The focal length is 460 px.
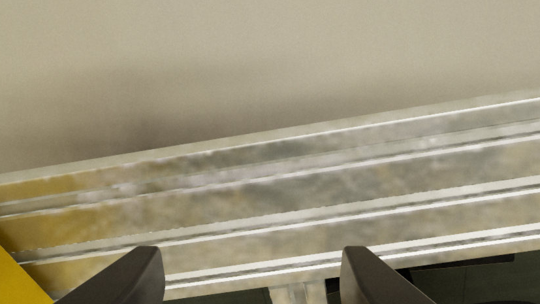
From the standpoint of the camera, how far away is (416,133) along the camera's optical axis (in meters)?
0.19

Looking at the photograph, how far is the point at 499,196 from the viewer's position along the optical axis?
0.697 feet

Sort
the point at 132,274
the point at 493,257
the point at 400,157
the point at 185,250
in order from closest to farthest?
the point at 132,274 < the point at 400,157 < the point at 185,250 < the point at 493,257

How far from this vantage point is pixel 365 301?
2.62 inches

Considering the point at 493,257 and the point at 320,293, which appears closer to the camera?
the point at 320,293

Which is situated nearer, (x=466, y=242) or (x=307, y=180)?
(x=307, y=180)

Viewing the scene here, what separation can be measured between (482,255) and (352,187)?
0.08 m

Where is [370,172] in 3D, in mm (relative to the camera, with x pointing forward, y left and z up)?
(203, -44, -9)

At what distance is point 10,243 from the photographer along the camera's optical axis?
22.1 cm

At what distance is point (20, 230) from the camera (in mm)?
217

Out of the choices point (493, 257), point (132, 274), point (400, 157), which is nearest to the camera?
point (132, 274)

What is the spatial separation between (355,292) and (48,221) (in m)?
0.18

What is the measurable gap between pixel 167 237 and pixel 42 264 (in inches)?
2.48

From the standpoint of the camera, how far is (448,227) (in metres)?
0.22

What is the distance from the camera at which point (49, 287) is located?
239 mm

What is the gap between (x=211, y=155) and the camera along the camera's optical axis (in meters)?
0.20

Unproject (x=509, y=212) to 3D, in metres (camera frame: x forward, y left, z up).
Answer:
(0.217, -0.113, -0.028)

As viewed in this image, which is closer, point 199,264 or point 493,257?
point 199,264

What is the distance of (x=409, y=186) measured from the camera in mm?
208

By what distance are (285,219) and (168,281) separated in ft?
0.24

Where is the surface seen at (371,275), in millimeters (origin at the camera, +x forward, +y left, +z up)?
(72, -16, -19)

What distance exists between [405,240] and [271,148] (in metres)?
0.09
